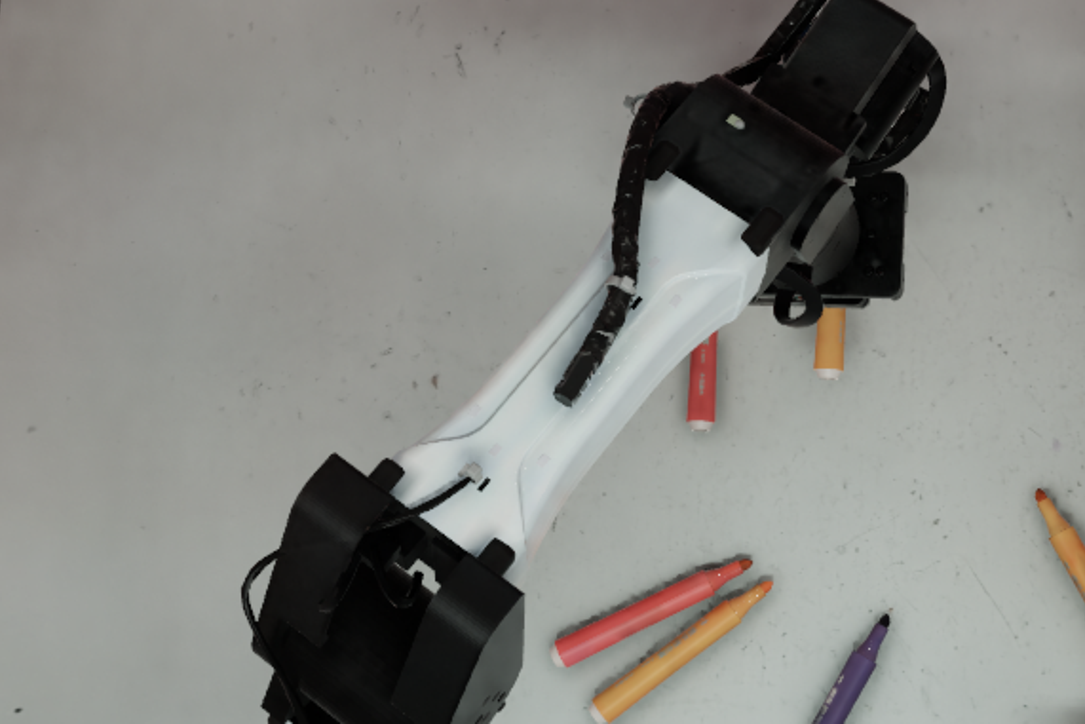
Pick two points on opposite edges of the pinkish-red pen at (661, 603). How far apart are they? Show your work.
Actual size ≈ 12.2 cm
Opposite edges: (553, 658), (749, 560)
Apparent size = √((749 − 553)² + (658 − 560)²) = 219 px
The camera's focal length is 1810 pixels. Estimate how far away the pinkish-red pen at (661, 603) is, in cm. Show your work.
Distance from the camera = focal length × actual size ÷ apparent size = 1810 × 12.2 ÷ 219 = 100.8 cm
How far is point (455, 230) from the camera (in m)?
1.089
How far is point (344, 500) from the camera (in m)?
0.664
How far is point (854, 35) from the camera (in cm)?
80.3
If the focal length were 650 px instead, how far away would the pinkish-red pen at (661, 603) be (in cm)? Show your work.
Distance from the camera = focal length × actual size ÷ apparent size = 650 × 12.2 ÷ 219 = 36.2 cm
